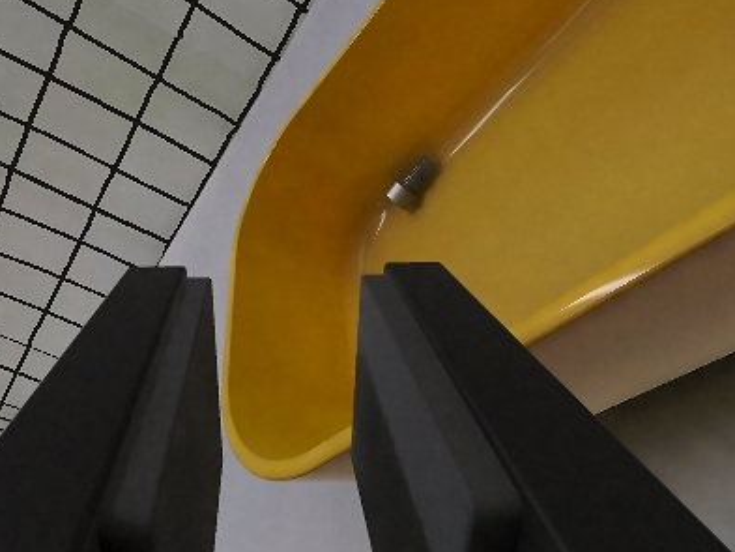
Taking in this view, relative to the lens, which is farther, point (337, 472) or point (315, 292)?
point (315, 292)

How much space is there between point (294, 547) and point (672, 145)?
0.199 meters

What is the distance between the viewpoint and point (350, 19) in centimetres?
41.0

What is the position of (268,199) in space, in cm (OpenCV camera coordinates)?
(-4.7, -3.5, 24.6)

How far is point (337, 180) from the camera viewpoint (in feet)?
0.838

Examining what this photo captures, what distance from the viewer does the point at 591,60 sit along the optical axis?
0.203m

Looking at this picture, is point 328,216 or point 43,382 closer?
point 43,382

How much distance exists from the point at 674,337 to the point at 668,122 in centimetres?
8.5

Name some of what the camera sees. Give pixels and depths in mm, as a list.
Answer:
- silver screw [425,167]: 241 mm

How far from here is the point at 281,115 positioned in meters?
0.450

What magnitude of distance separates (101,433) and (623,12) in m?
0.221

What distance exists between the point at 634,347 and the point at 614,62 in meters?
0.122

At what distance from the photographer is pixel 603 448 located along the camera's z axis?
0.113ft

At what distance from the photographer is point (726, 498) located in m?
0.127

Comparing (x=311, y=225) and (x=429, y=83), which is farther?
(x=311, y=225)

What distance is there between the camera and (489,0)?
21.0 cm

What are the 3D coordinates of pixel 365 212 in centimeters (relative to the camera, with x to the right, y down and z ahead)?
(-0.2, -3.1, 26.4)

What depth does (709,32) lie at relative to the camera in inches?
6.81
